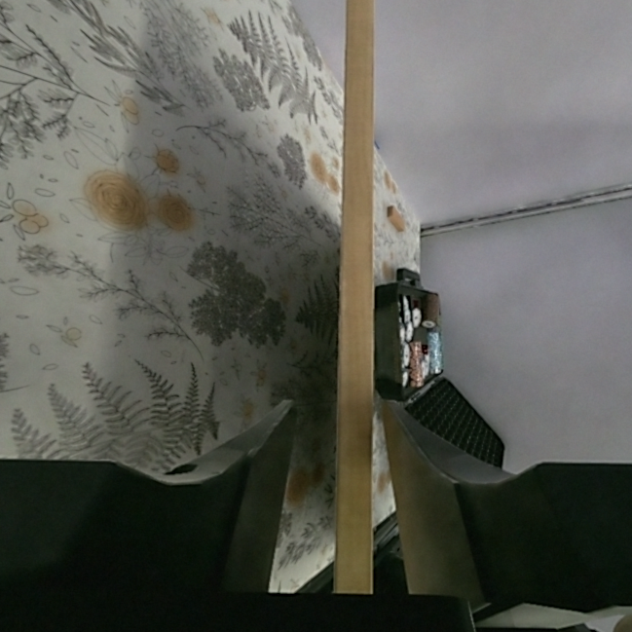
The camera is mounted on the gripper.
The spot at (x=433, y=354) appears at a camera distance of 28.2 in.
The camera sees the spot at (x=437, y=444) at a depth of 3.5 in.
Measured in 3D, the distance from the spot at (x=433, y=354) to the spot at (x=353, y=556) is 25.3 in.
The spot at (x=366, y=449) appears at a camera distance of 5.3 in.
